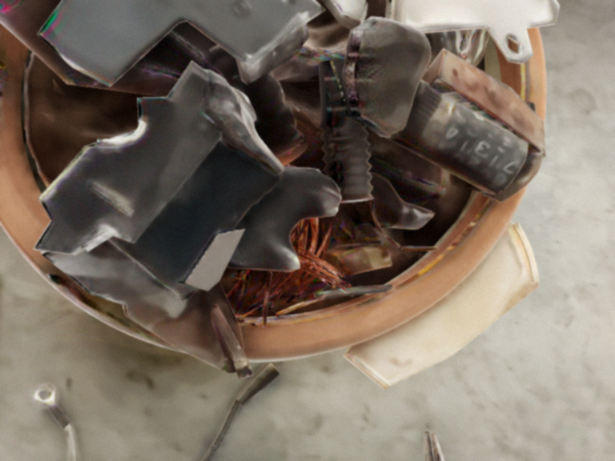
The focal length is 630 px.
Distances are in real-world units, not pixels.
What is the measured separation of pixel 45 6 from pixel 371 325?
0.134m

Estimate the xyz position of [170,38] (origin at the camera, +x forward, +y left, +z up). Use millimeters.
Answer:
(189, 41, 58)

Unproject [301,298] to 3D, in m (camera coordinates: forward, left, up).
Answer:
(0.212, 0.002, -0.023)

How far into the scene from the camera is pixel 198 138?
0.161m

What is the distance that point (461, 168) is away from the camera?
18.8 centimetres

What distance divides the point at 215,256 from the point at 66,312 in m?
0.132

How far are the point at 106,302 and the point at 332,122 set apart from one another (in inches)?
3.47

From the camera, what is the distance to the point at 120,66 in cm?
16.9

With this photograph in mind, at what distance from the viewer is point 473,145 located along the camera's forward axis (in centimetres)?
18.4

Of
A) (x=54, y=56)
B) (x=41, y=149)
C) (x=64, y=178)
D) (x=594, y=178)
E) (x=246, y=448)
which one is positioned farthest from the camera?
(x=594, y=178)

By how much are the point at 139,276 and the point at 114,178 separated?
0.027 m

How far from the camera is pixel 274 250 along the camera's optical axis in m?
0.180

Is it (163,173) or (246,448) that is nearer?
(163,173)

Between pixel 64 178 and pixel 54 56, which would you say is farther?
pixel 54 56

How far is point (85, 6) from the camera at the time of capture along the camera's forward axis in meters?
0.167

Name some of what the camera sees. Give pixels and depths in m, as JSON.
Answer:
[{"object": "black motor", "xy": [140, 210], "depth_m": 0.157}, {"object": "cream pot", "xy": [477, 294], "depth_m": 0.207}, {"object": "white wire", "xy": [36, 394], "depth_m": 0.261}, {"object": "dark wire", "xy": [263, 378], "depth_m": 0.263}, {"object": "dark electrical component", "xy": [470, 106], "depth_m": 0.183}, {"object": "dark ribbed component", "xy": [355, 94], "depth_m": 0.176}]

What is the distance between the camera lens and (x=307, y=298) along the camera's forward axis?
8.30 inches

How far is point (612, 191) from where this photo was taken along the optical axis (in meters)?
0.295
